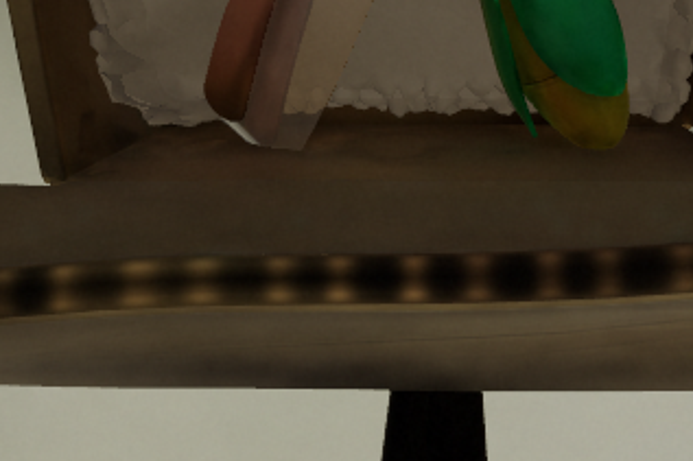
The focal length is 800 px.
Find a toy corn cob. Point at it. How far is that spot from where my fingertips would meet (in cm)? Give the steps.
Where the fingertips would meet: pixel (436, 423), depth ≈ 11.2 cm
Toy corn cob: pixel (543, 27), depth ≈ 26.4 cm
Ahead = object depth - fingertip depth = 26.4 - 11.2 = 15.2 cm
Right of the fingertips ≈ 3.3 cm
Down from the fingertips ≈ -11.2 cm
Distance = √(ahead² + right² + down²) = √(15.2² + 3.3² + (-11.2)²) = 19.2 cm
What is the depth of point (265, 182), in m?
0.243
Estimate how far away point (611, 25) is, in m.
0.268
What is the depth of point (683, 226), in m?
0.187
